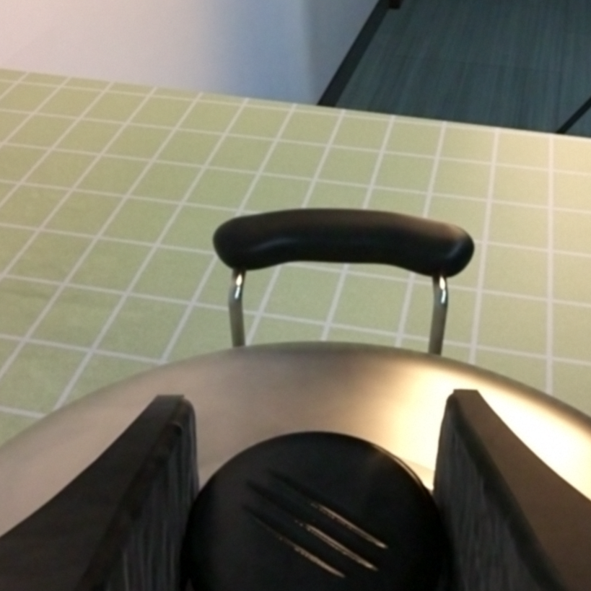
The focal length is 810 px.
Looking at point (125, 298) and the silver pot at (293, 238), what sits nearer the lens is the silver pot at (293, 238).
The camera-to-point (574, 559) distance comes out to 76 millimeters.
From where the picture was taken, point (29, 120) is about 628 millimeters away.
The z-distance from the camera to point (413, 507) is 113 millimeters.
